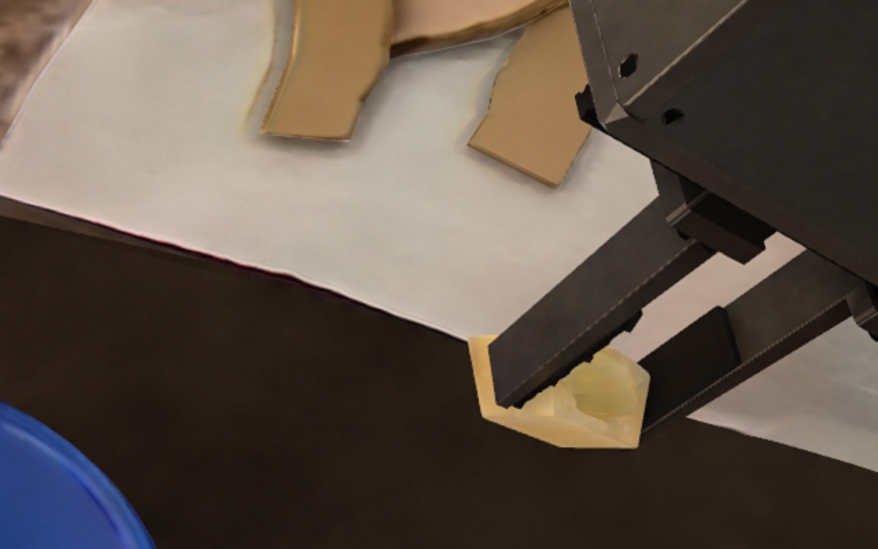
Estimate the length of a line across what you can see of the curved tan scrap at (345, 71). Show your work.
Actual span ≈ 3.7 cm
Edges: (289, 57), (377, 80)
Span in the image = √((377 - 289)² + (80 - 57)²) = 91 px
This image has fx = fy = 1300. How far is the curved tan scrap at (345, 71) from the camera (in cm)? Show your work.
Depth = focal length × actual span / span in the image = 1300 × 3.7 / 91 = 52.9 cm
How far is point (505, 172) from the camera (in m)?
0.494
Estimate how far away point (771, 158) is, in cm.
26.4
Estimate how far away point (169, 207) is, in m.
0.475
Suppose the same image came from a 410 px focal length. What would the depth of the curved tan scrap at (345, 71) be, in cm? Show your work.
Depth = focal length × actual span / span in the image = 410 × 3.7 / 91 = 16.7 cm
